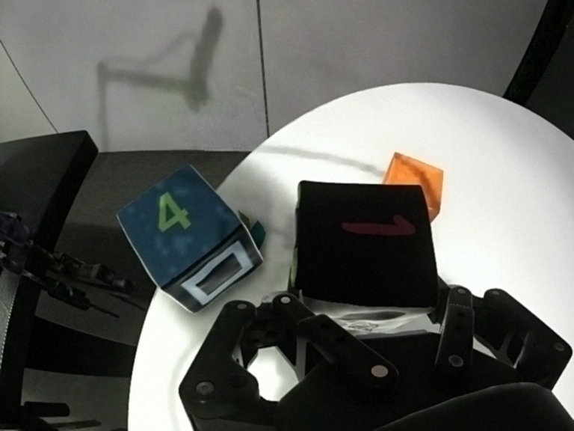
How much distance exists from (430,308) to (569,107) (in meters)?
1.108

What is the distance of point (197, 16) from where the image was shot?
718 millimetres

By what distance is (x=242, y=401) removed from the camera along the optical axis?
66 millimetres

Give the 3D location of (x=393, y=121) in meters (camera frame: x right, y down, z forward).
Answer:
(0.149, -0.131, 0.357)

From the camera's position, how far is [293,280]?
0.133 metres

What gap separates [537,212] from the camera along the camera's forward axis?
28.1 cm

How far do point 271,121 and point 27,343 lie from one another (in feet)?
3.607

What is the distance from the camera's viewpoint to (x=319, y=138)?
337 mm

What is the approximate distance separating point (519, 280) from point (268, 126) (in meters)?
1.076

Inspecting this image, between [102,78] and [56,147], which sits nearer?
[56,147]

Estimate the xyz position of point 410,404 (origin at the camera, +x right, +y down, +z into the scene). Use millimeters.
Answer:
(34, 52, 60)

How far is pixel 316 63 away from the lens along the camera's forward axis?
87.1cm

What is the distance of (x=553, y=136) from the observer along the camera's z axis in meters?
0.370

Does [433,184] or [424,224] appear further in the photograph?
[433,184]

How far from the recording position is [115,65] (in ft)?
2.797

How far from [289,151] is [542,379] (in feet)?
1.028

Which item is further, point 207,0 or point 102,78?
point 102,78
